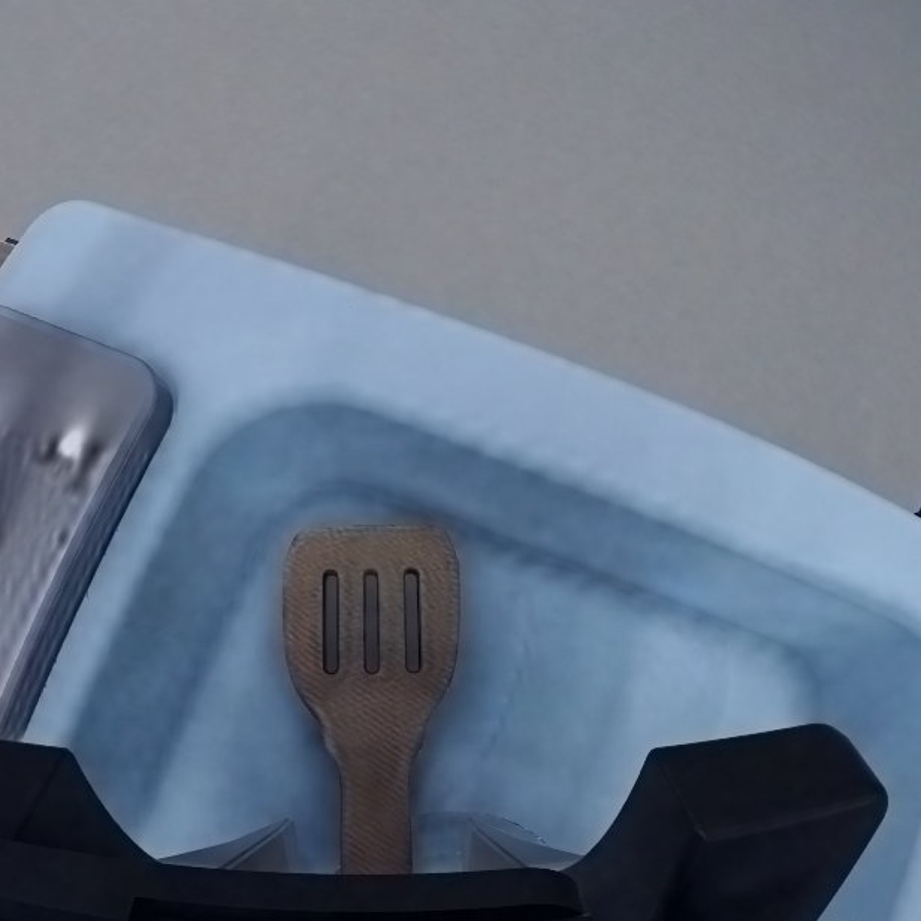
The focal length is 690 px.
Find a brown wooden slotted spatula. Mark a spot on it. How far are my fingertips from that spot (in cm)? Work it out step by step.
Where the fingertips would meet: at (378, 833), depth ≈ 14.7 cm
Brown wooden slotted spatula: at (390, 722), depth ≈ 15.6 cm
Forward = object depth − fingertip depth = 15.6 − 14.7 = 0.9 cm
Right of the fingertips ≈ 0.3 cm
Down from the fingertips ≈ -2.6 cm
Straight-line distance = √(forward² + right² + down²) = √(0.9² + 0.3² + (-2.6)²) = 2.8 cm
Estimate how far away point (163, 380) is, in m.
0.12
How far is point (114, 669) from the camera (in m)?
0.12
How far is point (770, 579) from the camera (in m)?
0.13
